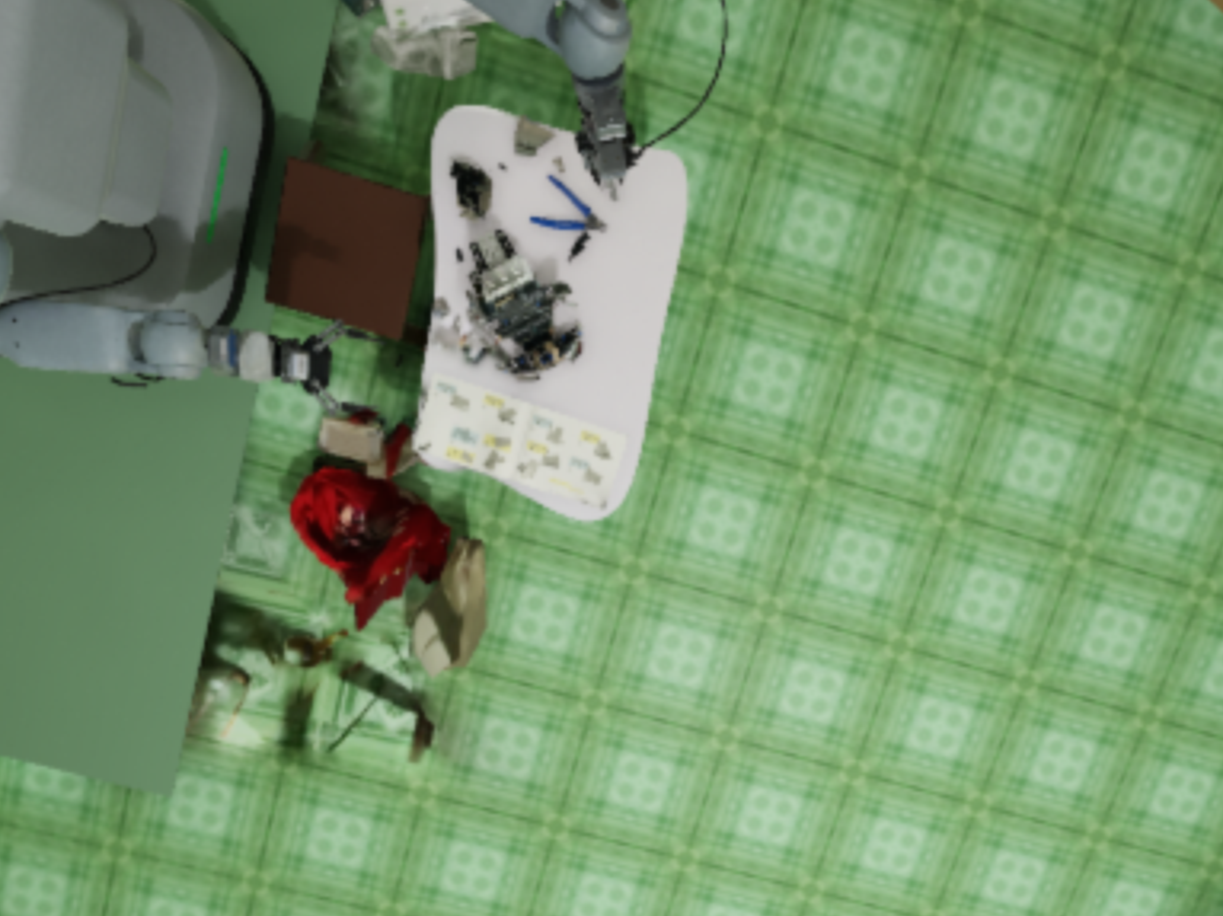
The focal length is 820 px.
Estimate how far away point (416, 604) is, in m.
1.775
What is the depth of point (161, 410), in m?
1.666
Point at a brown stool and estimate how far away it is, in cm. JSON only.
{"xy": [340, 240], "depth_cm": 147.5}
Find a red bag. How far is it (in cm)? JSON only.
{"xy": [387, 531], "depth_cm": 165.3}
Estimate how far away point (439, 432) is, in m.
1.444
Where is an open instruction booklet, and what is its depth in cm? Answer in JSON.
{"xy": [522, 451], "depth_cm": 145.7}
